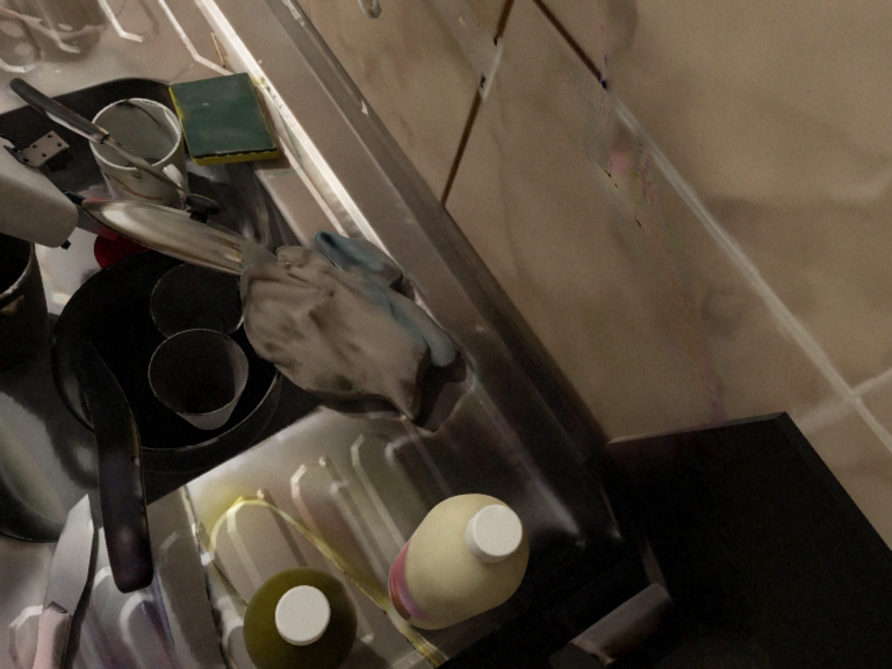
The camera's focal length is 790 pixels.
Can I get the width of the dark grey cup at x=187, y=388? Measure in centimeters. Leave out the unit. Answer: 9.1
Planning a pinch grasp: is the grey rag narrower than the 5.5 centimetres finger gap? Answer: no
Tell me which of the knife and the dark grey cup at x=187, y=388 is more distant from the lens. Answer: dark grey cup
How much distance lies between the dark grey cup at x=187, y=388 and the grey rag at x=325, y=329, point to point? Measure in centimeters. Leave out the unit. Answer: 18.0
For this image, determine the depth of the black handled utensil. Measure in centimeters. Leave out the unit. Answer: 82.0
